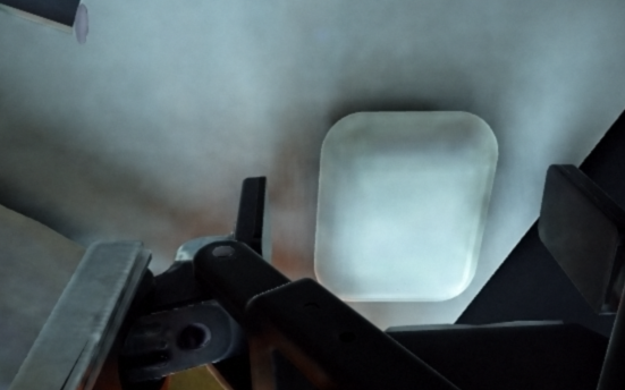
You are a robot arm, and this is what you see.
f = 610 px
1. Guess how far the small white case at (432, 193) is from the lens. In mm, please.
About 150 mm.
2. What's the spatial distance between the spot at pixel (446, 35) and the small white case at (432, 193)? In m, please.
About 0.040 m.
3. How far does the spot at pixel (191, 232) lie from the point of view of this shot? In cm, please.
About 17.9 cm.
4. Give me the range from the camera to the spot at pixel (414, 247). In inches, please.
About 6.2 in.
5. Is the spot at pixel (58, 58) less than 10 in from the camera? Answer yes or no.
Yes.
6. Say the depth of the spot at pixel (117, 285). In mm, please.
About 101 mm.
